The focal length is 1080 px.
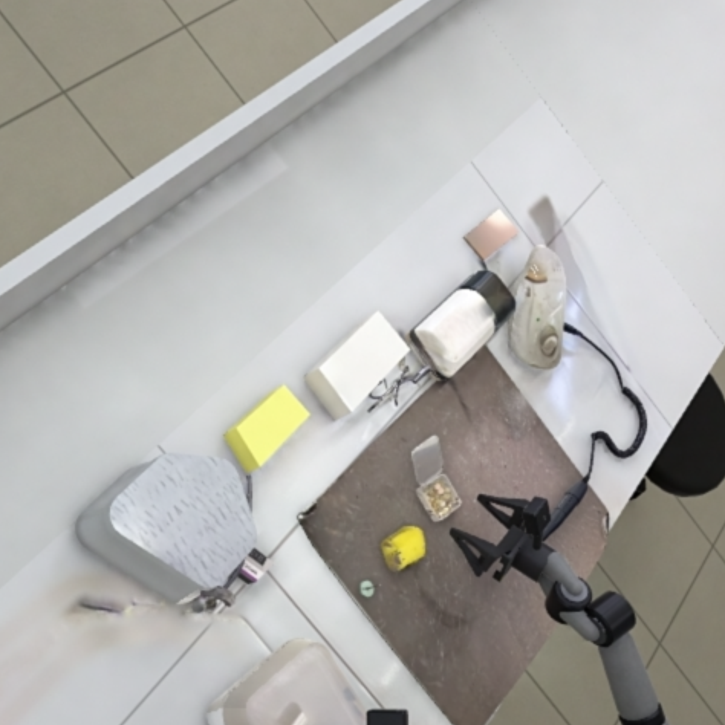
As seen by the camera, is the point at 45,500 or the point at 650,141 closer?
the point at 45,500

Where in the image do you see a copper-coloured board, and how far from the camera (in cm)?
[490, 227], 193.0 cm

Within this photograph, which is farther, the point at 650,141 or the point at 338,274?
the point at 650,141

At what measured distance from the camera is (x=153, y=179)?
1198 mm

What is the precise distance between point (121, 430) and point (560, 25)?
1.371 meters

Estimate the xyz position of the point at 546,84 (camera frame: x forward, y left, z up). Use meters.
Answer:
(2.167, -0.369, 0.556)

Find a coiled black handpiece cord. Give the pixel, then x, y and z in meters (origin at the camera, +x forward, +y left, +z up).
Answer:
(601,433), at (1.914, -0.426, -0.127)

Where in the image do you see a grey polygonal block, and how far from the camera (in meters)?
(175, 549), 1.291 meters

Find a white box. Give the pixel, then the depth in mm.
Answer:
[367,347], 1629 mm

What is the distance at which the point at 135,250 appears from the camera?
1.507 meters

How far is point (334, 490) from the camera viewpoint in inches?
61.64

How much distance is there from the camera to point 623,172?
87.53 inches

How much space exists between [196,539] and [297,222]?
58.5cm

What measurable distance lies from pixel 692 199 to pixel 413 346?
0.934 metres

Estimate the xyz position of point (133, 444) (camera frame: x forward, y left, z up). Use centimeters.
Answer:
(141.3, 30.1, -10.8)

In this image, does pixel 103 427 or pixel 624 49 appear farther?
pixel 624 49

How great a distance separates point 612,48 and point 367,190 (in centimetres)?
85.7

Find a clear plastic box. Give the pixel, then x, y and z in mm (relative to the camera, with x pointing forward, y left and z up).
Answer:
(424, 468), at (1645, -95, -163)

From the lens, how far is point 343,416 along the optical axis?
1.591 metres

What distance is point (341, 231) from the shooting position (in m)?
1.736

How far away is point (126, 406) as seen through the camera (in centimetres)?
142.4

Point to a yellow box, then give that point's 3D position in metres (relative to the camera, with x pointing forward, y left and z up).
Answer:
(247, 433), at (1.468, 0.158, -0.097)

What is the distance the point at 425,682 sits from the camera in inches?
61.05
